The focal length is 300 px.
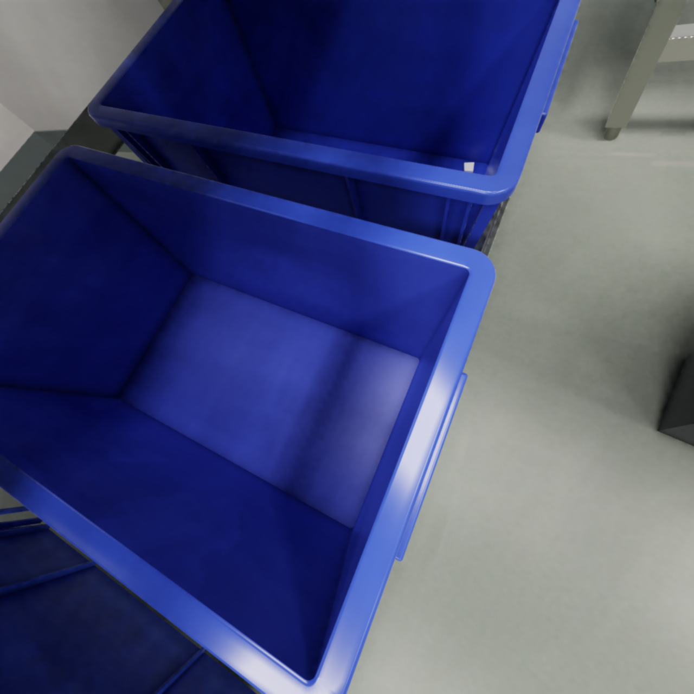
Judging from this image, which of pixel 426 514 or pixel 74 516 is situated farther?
pixel 426 514

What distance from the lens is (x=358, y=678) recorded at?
0.503m

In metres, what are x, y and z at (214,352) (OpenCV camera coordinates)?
(-0.229, 0.010, 0.522)

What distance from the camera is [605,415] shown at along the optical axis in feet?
1.715

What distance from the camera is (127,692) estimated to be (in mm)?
308

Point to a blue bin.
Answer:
(190,364)

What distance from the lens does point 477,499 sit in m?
0.539

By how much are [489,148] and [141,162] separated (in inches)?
20.82

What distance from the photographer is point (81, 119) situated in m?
0.687

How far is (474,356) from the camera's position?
2.062ft

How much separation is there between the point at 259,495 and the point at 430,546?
34.0 centimetres

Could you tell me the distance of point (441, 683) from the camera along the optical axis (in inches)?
18.46

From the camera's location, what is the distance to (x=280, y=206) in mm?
290

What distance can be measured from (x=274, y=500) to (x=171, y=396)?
26.1 cm

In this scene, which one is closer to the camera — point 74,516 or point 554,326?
point 74,516

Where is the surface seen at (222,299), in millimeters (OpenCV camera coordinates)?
(-228, -88, 553)

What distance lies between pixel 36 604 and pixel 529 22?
3.003 ft

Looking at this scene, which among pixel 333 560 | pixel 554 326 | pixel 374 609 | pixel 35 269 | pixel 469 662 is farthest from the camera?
pixel 554 326
